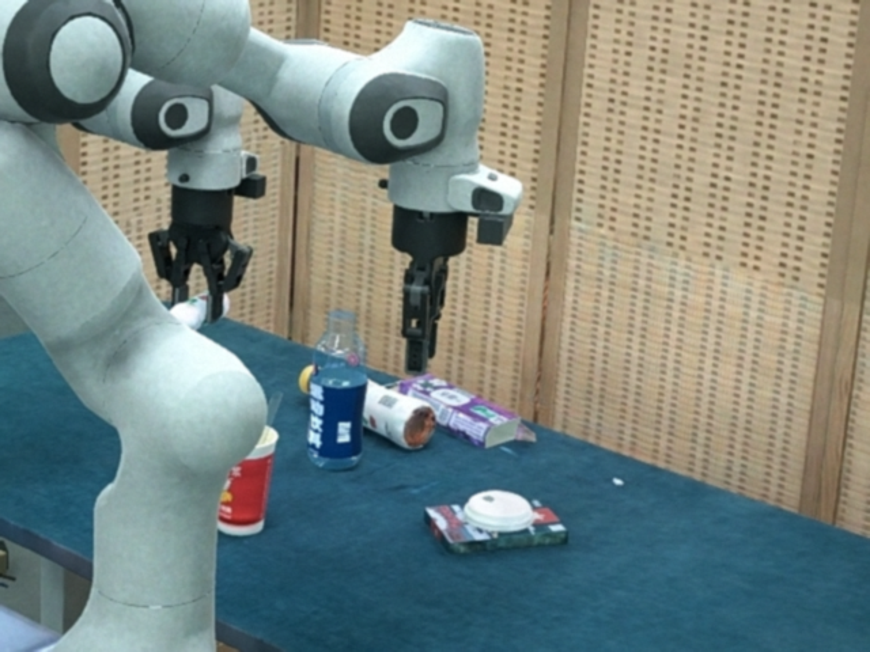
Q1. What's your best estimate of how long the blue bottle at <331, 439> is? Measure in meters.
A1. It's about 0.20m long.

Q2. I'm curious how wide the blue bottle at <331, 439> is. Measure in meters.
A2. Around 0.07m, I'd say.

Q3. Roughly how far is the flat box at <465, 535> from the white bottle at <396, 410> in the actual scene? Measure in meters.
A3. Somewhere around 0.31m.

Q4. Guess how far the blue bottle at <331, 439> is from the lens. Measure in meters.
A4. The depth is 2.51m.

